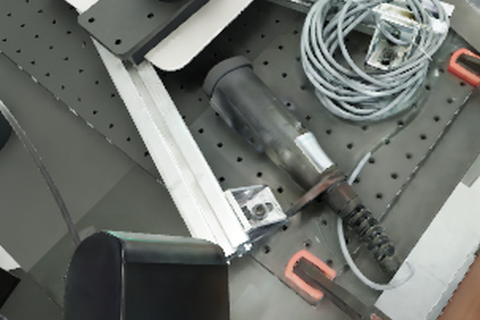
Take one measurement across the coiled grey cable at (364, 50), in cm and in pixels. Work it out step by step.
Real size: about 13.1 cm
Endpoints: (301, 50), (435, 50)
Size in pixels = 435 - 301 = 134 px
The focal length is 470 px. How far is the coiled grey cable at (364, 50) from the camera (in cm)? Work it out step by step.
Distance from the camera = focal length * real size / size in pixels = 470 * 13.1 / 134 = 45.9 cm
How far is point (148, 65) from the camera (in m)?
0.456
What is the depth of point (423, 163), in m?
0.457
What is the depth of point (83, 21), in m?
0.447
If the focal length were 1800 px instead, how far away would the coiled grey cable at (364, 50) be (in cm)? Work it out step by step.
Distance from the camera = focal length * real size / size in pixels = 1800 * 13.1 / 134 = 176.0 cm
